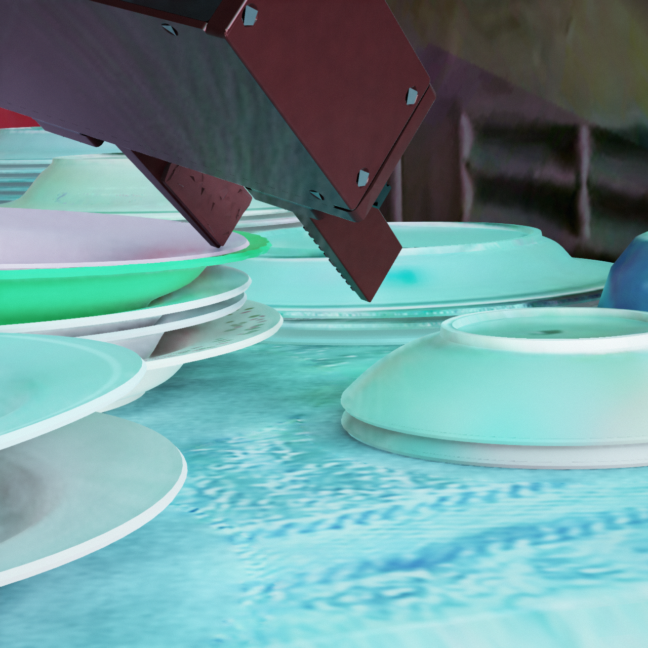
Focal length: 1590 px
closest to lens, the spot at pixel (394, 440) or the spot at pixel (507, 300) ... the spot at pixel (394, 440)
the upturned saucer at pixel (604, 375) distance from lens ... 45.5 centimeters
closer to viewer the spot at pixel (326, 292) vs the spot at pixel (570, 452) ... the spot at pixel (570, 452)
